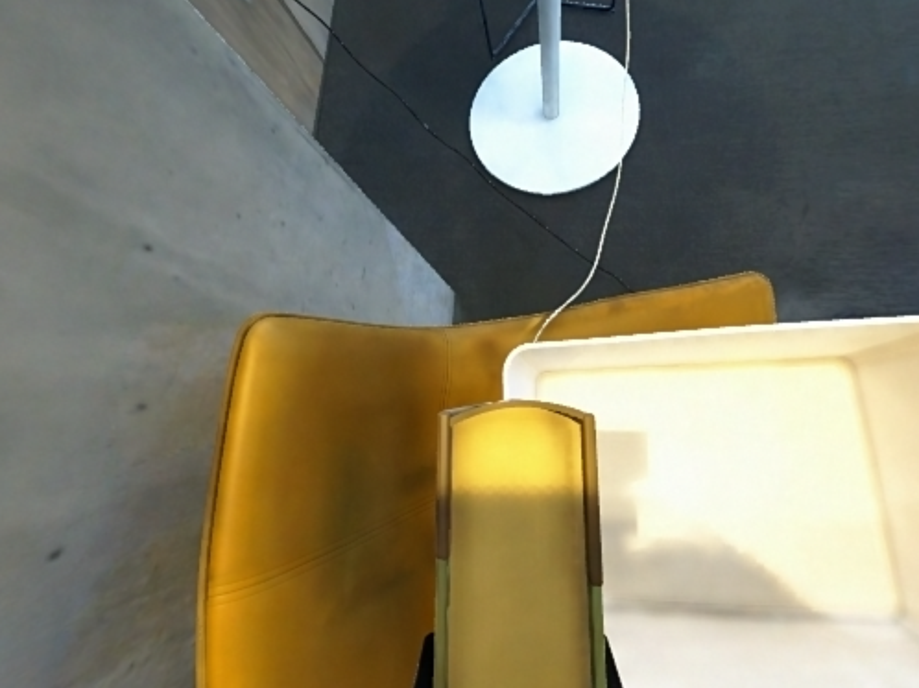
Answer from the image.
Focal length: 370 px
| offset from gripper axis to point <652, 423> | 6.8 inches right, 1.7 inches down |
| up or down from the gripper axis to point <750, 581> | down |
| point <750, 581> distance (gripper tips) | 17.0 inches |
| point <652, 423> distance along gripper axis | 13.6 inches |
